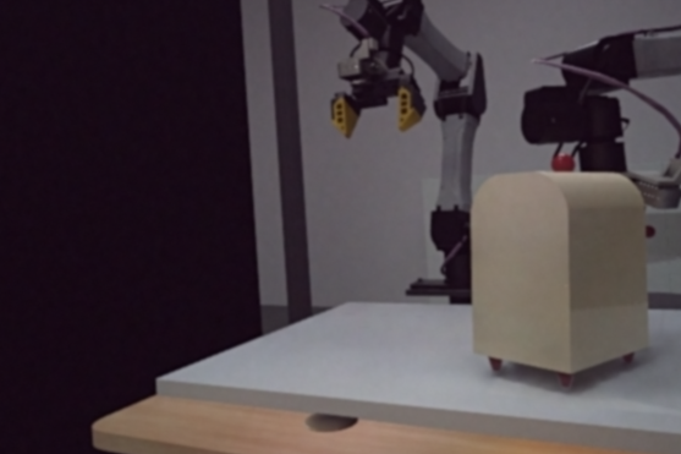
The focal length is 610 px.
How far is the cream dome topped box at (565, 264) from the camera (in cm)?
65.8
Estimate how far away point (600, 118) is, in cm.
77.2
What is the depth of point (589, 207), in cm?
61.7
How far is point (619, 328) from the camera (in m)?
0.643
